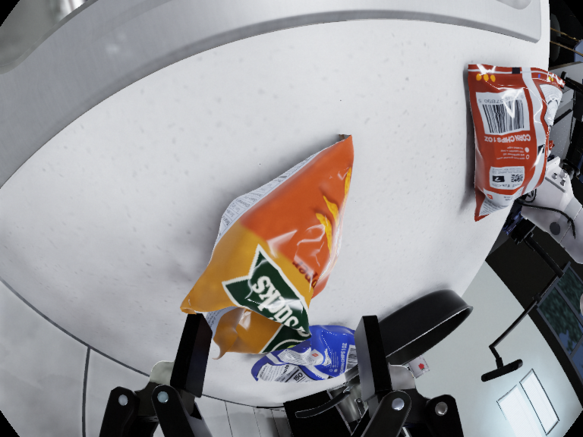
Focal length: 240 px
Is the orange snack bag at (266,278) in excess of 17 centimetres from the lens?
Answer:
Nope
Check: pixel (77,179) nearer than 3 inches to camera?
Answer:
Nope
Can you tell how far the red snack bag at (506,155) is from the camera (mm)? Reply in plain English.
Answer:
Along the camera's viewing axis, the red snack bag at (506,155) is 134 millimetres out.
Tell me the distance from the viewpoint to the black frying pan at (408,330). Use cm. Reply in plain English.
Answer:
The distance between the lens and the black frying pan at (408,330) is 28.5 centimetres.
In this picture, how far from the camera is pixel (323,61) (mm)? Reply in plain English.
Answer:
The depth of pixel (323,61) is 99 millimetres.
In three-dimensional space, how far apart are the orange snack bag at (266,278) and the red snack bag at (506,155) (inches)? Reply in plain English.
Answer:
The vector from the orange snack bag at (266,278) to the red snack bag at (506,155) has a length of 7.9 inches.
